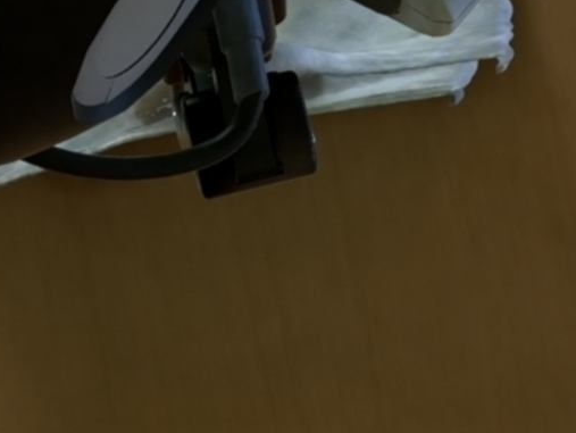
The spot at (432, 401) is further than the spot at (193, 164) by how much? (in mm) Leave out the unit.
229
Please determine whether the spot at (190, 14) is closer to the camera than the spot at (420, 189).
Yes.
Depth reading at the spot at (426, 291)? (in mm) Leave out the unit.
1065
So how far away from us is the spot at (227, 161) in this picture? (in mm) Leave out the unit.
905
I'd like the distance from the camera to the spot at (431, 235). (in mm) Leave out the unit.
1070
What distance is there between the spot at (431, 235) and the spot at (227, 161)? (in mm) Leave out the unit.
173
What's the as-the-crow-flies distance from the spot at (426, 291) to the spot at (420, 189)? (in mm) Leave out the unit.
28
